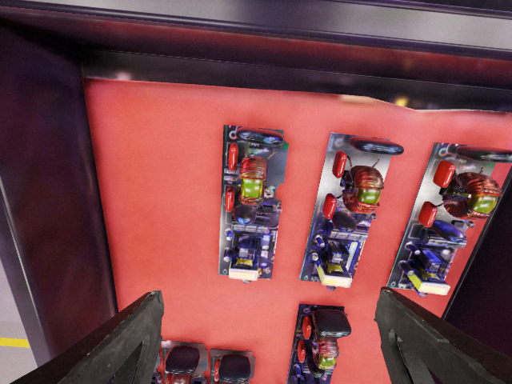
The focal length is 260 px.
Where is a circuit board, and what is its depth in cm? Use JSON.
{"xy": [440, 218], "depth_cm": 26.5}
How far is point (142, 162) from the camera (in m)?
0.254
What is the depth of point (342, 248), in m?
0.267
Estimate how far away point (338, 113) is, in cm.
23.3
